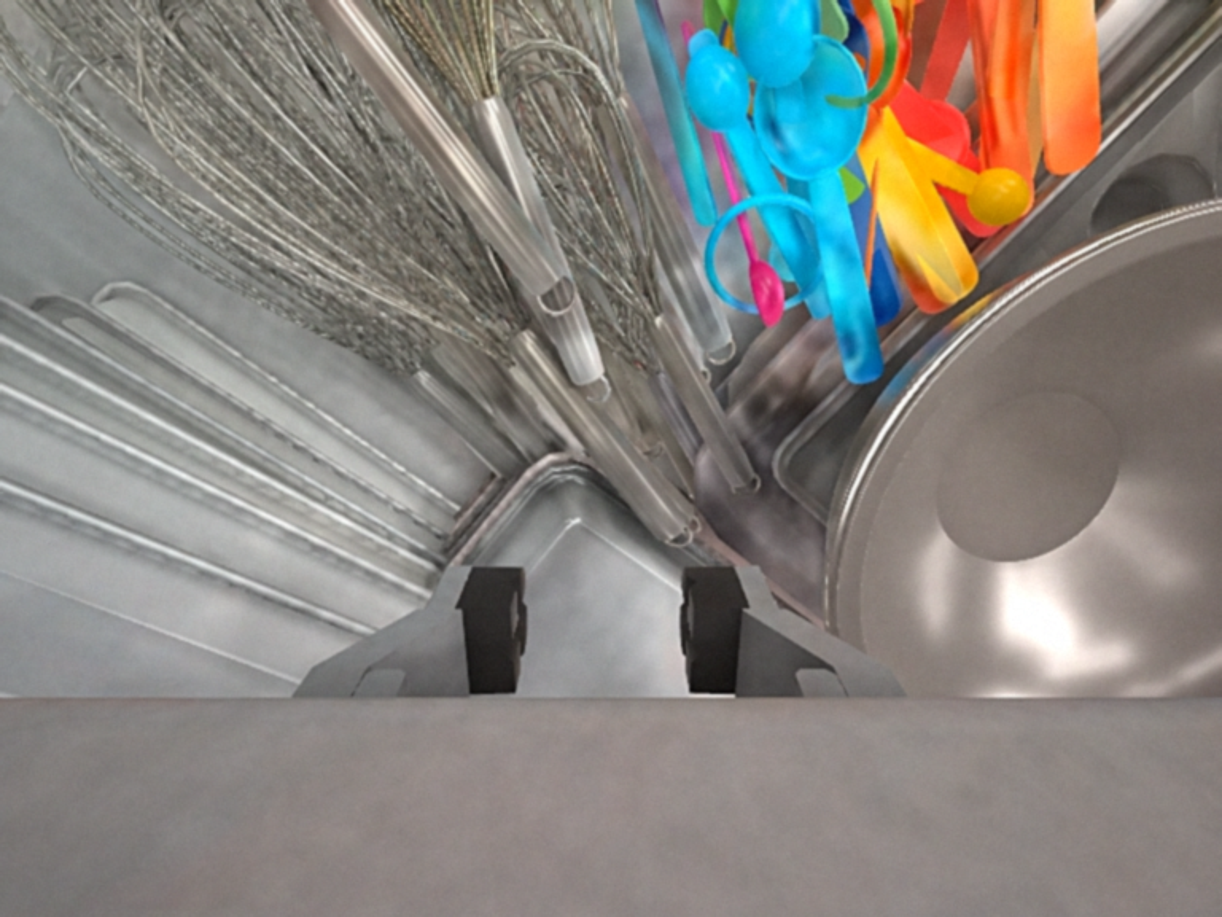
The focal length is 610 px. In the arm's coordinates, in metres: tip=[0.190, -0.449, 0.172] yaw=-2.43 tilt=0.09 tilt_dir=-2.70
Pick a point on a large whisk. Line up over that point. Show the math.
Large whisk: at (524, 347)
Where the gripper would land: (579, 408)
Offset right in the picture ≈ -0.021 m
Offset up in the picture ≈ 0.026 m
Picture right, in the arm's axes = (cos(yaw), sin(yaw)) = (cos(-2.43), sin(-2.43)) = (-0.757, -0.653)
Picture up, in the arm's axes = (-sin(yaw), cos(yaw)) = (0.653, -0.757)
Move = offset right × picture right + offset up × picture up = -0.021 × (-0.757, -0.653) + 0.026 × (0.653, -0.757) = (0.033, -0.006) m
Target = tip + move = (0.190, -0.449) + (0.033, -0.006) = (0.223, -0.455) m
Distance to move = √(0.033² + (-0.006)²) = 0.034 m
Lined up to begin with (within 0.02 m)? 0.034 ≥ 0.02, so no
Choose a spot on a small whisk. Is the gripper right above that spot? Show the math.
Small whisk: at (654, 320)
Where the gripper would land: (579, 408)
Offset right in the picture ≈ 0.034 m
Offset up in the picture ≈ 0.032 m
Picture right, in the arm's axes = (cos(yaw), sin(yaw)) = (cos(-2.43), sin(-2.43)) = (-0.757, -0.653)
Picture up, in the arm's axes = (-sin(yaw), cos(yaw)) = (0.653, -0.757)
Move = offset right × picture right + offset up × picture up = 0.034 × (-0.757, -0.653) + 0.032 × (0.653, -0.757) = (-0.005, -0.046) m
Target = tip + move = (0.190, -0.449) + (-0.005, -0.046) = (0.185, -0.495) m
Distance to move = √((-0.005)² + (-0.046)²) = 0.046 m
Lined up (within 0.02 m)? 0.046 ≥ 0.02, so no
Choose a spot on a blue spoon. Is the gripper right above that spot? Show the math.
Blue spoon: at (786, 45)
Where the gripper would land: (579, 408)
Offset right in the picture ≈ 0.071 m
Offset up in the picture ≈ 0.125 m
Picture right, in the arm's axes = (cos(yaw), sin(yaw)) = (cos(-2.43), sin(-2.43)) = (-0.757, -0.653)
Picture up, in the arm's axes = (-sin(yaw), cos(yaw)) = (0.653, -0.757)
Move = offset right × picture right + offset up × picture up = 0.071 × (-0.757, -0.653) + 0.125 × (0.653, -0.757) = (0.028, -0.141) m
Target = tip + move = (0.190, -0.449) + (0.028, -0.141) = (0.218, -0.590) m
Distance to move = √(0.028² + (-0.141)²) = 0.144 m
Lined up (within 0.02 m)? 0.144 ≥ 0.02, so no
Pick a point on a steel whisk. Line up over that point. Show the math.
Steel whisk: at (428, 123)
Where the gripper would land: (579, 408)
Offset right in the picture ≈ -0.043 m
Offset up in the picture ≈ 0.098 m
Picture right, in the arm's axes = (cos(yaw), sin(yaw)) = (cos(-2.43), sin(-2.43)) = (-0.757, -0.653)
Picture up, in the arm's axes = (-sin(yaw), cos(yaw)) = (0.653, -0.757)
Move = offset right × picture right + offset up × picture up = -0.043 × (-0.757, -0.653) + 0.098 × (0.653, -0.757) = (0.097, -0.046) m
Target = tip + move = (0.190, -0.449) + (0.097, -0.046) = (0.287, -0.495) m
Distance to move = √(0.097² + (-0.046)²) = 0.107 m
Lined up to begin with (within 0.02 m)? 0.107 ≥ 0.02, so no
